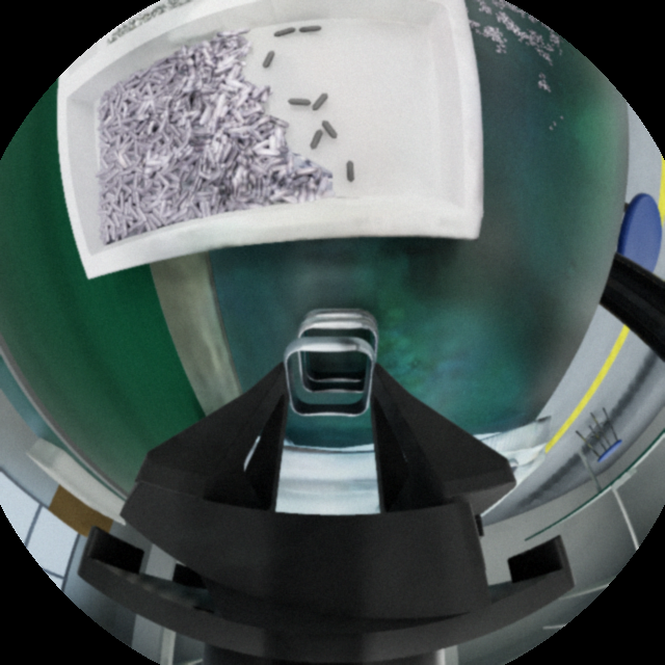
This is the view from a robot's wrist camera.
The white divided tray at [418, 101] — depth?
That's 7.0 cm.

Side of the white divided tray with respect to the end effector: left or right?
I'm going with right.

